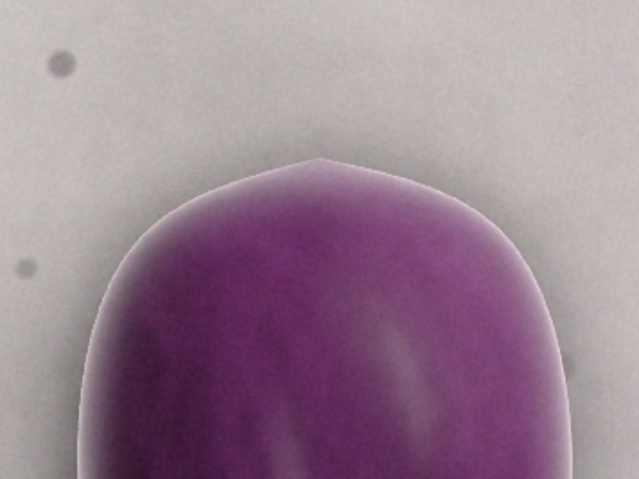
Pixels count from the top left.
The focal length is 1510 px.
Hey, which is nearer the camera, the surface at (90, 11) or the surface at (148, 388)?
surface at (148, 388)

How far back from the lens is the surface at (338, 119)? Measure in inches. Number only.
5.6

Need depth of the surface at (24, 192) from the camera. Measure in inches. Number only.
5.5

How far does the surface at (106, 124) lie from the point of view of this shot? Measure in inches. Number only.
5.6

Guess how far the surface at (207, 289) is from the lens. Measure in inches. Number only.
4.1

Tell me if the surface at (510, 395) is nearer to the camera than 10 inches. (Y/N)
Y.

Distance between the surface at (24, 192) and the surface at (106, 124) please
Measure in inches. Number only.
0.4

